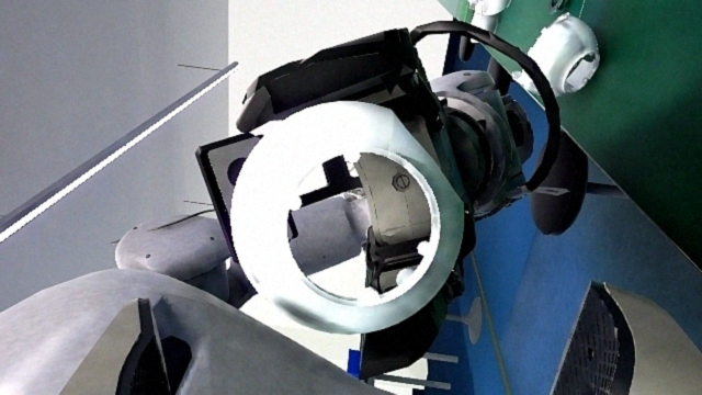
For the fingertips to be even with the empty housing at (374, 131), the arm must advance 31 millimetres.
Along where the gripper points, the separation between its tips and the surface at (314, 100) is 65 millimetres.
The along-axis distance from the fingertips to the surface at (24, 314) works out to 127 millimetres.
